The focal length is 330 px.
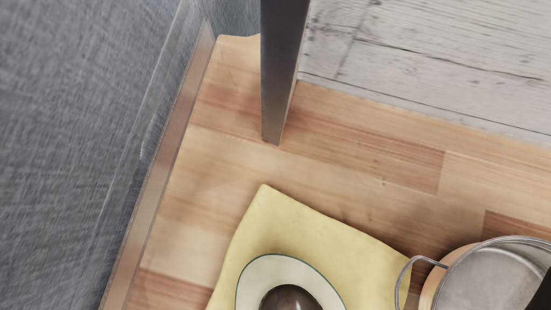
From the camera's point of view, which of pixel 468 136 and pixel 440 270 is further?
pixel 468 136

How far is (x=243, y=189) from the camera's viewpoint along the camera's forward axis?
0.208 m

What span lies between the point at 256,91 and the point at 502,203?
0.562ft

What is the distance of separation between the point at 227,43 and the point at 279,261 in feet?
0.479

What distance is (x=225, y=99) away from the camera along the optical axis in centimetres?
21.9

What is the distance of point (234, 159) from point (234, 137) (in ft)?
0.046

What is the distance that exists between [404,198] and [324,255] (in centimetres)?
6.2

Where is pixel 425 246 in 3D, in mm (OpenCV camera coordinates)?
(91, 56, 202)

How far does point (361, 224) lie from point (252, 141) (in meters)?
0.086

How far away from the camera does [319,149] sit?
213mm

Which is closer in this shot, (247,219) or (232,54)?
(247,219)

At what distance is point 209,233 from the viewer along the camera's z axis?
20.4 centimetres

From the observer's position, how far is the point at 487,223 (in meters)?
0.205

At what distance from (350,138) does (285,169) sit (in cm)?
4.7

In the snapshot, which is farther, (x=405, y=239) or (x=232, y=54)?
(x=232, y=54)

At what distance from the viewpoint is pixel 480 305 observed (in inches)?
7.68

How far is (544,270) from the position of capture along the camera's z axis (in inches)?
7.72

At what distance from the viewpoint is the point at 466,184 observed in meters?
0.209

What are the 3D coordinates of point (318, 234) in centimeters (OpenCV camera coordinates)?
(2.6, 4.7, 19.6)

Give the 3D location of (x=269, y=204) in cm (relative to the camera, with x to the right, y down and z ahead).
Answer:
(-0.4, 3.0, 20.0)

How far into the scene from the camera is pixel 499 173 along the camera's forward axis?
0.211 m
